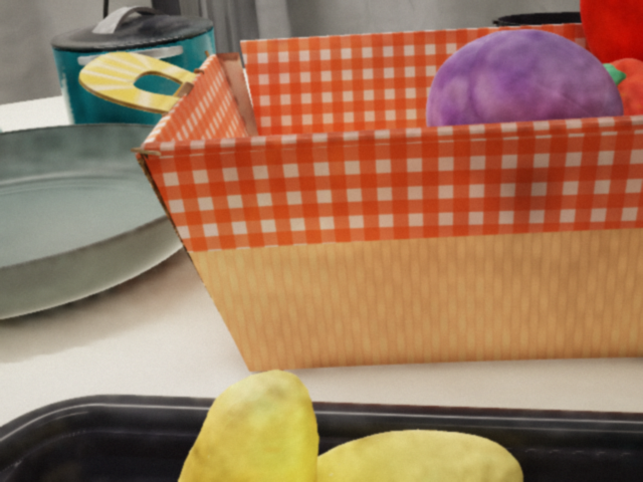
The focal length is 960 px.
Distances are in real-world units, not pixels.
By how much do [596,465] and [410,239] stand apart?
0.105 m

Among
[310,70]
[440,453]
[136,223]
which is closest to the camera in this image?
[440,453]

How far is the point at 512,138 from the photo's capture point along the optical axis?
320 millimetres

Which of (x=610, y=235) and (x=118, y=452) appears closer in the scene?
(x=118, y=452)

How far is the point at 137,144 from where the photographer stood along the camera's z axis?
61.6 centimetres

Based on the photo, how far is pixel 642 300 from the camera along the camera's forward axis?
0.351 meters

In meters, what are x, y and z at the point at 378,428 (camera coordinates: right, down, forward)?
(0.017, 0.057, 0.290)

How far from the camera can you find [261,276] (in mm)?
355

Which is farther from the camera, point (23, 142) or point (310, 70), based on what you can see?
point (23, 142)

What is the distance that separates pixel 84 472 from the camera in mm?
316

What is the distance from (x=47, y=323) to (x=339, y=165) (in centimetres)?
18.5

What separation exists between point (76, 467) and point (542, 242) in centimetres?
17.7

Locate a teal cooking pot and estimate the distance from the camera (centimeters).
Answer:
[160,28], 64.3 centimeters

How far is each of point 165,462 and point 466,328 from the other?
125 mm

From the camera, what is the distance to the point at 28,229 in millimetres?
544

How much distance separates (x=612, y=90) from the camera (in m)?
0.356

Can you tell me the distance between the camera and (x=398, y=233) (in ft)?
1.122

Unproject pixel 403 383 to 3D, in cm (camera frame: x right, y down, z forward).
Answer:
(3.1, 5.4, 36.5)
